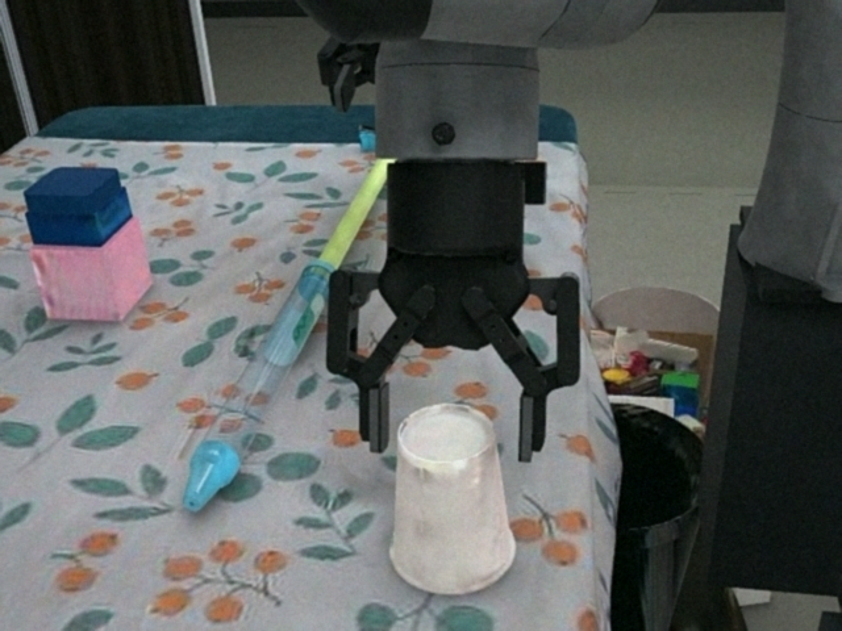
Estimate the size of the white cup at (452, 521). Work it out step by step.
Actual size ≈ 10.8 cm
Edge pixels: (452, 403), (452, 593)
Size in pixels = 593 − 403 = 190 px
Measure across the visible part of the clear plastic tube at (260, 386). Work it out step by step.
Actual size ≈ 2.9 cm
Edge pixels: (241, 376), (276, 394)
Size in pixels = √((276 − 241)² + (394 − 376)²) = 39 px
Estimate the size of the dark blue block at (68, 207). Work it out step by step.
Actual size ≈ 8.6 cm
Edge pixels: (27, 207), (130, 207)
Size in pixels = 130 − 27 = 103 px
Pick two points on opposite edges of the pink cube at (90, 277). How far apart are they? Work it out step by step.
Actual size ≈ 9.7 cm
Edge pixels: (40, 292), (148, 262)
Size in pixels = √((148 − 40)² + (292 − 262)²) = 112 px
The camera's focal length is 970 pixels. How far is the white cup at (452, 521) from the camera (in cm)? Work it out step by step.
Depth = focal length × actual size / size in pixels = 970 × 10.8 / 190 = 55.1 cm
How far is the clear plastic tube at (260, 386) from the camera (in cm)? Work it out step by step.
Depth = focal length × actual size / size in pixels = 970 × 2.9 / 39 = 72.1 cm
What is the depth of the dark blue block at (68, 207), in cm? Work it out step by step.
Depth = focal length × actual size / size in pixels = 970 × 8.6 / 103 = 81.0 cm
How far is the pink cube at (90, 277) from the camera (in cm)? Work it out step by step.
Depth = focal length × actual size / size in pixels = 970 × 9.7 / 112 = 84.0 cm
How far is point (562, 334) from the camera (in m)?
0.518
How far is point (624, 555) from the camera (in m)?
1.201
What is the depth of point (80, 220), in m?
0.806
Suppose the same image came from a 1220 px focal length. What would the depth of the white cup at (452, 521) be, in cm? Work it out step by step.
Depth = focal length × actual size / size in pixels = 1220 × 10.8 / 190 = 69.3 cm
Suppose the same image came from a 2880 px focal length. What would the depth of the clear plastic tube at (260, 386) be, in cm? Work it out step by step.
Depth = focal length × actual size / size in pixels = 2880 × 2.9 / 39 = 214.2 cm
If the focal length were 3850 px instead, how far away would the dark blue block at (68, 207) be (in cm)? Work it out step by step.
Depth = focal length × actual size / size in pixels = 3850 × 8.6 / 103 = 321.5 cm
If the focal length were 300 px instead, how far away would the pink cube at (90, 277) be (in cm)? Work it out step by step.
Depth = focal length × actual size / size in pixels = 300 × 9.7 / 112 = 26.0 cm
